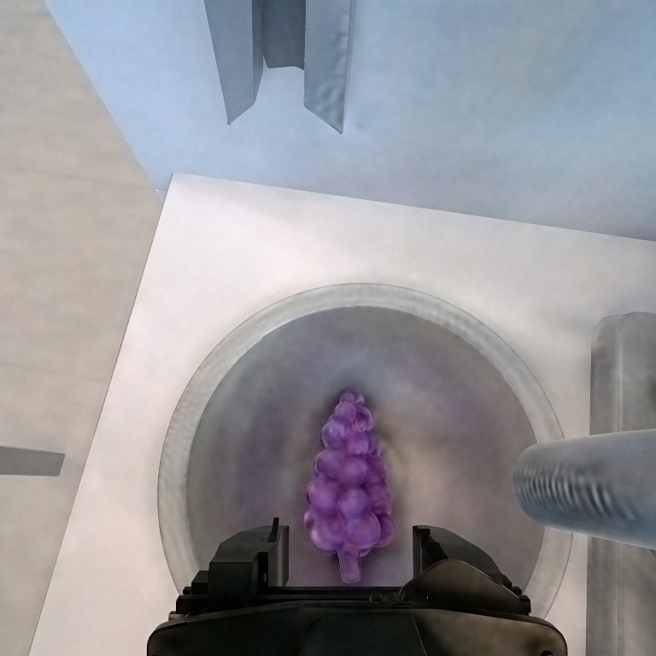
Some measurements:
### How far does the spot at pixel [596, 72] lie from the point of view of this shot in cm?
15.1 centimeters, roughly.

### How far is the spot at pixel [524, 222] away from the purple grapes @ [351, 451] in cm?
Somewhere around 13.0 centimeters.

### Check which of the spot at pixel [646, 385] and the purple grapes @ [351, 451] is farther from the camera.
The purple grapes @ [351, 451] lies farther out.

